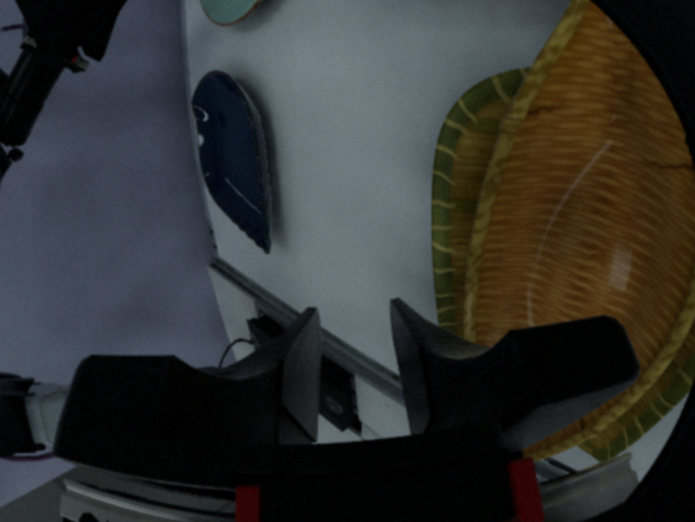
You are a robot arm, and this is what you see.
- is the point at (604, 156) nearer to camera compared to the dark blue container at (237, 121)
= yes
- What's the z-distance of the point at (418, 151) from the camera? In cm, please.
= 20.9
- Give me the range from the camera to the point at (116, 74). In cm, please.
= 38.3
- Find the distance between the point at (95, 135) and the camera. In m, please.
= 0.395
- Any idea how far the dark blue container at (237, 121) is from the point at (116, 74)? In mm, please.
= 270
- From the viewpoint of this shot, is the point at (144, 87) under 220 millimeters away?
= no
